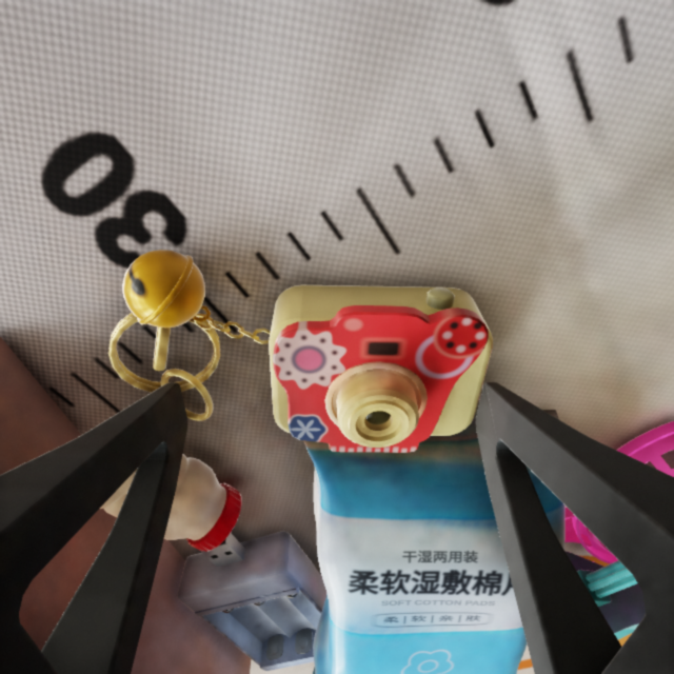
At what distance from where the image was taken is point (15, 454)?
0.125 m

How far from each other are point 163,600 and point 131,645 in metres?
0.095

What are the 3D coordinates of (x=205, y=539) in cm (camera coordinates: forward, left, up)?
(14.7, 4.2, -6.4)

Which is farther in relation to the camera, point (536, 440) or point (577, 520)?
point (577, 520)

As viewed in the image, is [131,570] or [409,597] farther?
[409,597]

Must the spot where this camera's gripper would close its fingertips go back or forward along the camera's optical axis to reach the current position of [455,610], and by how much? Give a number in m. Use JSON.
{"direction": "forward", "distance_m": 0.020}

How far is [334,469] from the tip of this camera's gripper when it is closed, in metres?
0.026

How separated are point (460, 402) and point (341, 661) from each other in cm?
9.4

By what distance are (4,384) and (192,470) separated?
0.057 m

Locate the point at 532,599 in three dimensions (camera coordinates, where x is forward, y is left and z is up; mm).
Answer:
(91, -38, -52)

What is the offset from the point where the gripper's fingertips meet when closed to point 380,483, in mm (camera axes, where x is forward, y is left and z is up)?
(14, -14, -26)

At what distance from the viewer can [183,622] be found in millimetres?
182

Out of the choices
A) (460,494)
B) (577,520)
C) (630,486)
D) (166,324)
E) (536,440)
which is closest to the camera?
(630,486)

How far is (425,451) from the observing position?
0.139 metres

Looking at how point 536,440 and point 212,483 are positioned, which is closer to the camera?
point 536,440

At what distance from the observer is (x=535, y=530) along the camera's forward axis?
9.8cm

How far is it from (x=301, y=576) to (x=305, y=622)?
5.3cm

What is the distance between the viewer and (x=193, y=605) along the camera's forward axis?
18.1 centimetres

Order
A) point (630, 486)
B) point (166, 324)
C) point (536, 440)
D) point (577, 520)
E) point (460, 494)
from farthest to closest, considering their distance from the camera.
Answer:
point (577, 520), point (460, 494), point (166, 324), point (536, 440), point (630, 486)

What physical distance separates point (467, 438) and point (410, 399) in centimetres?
4.5

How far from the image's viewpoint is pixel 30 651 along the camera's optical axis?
6.1 centimetres

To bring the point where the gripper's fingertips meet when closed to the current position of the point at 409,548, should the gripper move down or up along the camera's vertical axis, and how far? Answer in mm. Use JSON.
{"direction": "down", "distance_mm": 43}

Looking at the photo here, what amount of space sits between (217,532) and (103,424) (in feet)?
0.249

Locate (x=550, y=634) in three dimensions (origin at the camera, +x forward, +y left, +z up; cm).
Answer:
(8.7, -4.0, -5.6)

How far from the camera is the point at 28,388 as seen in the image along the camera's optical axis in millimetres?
134

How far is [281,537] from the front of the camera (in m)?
0.180

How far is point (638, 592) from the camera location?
0.180 meters
